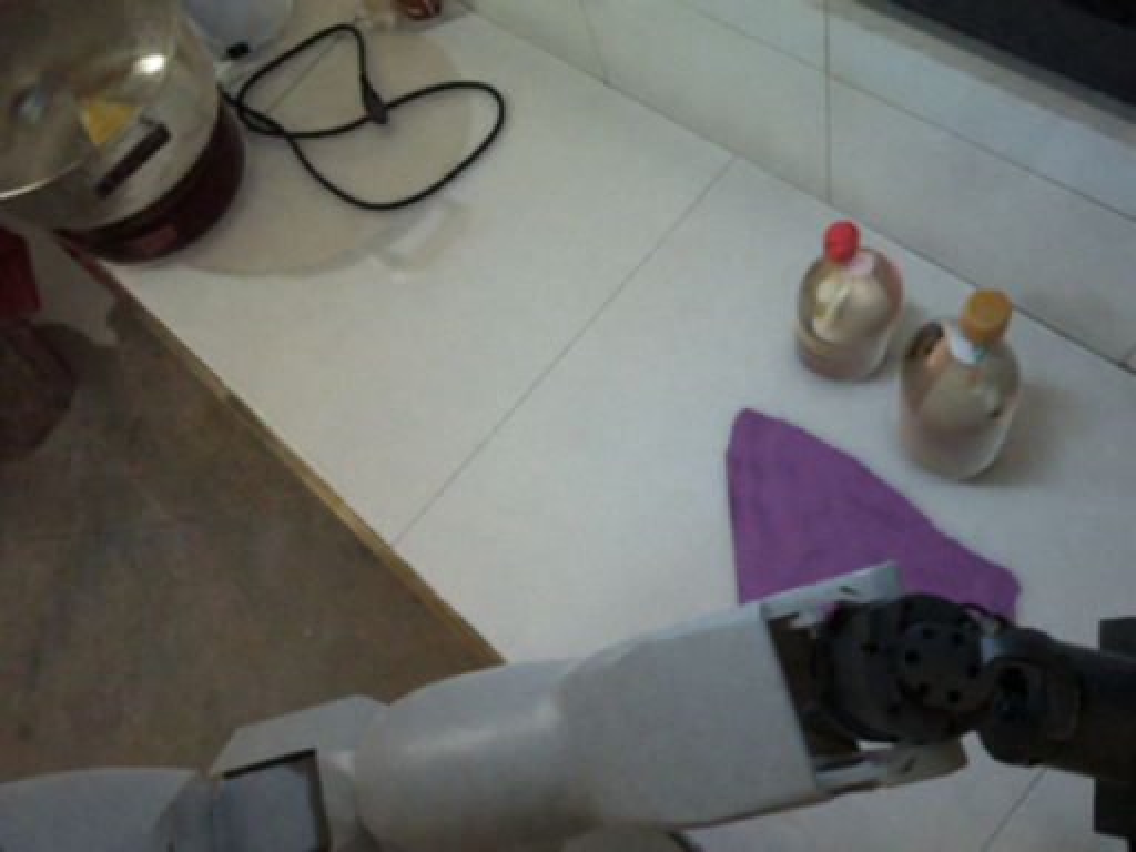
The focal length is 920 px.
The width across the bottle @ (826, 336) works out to 88 millimetres.
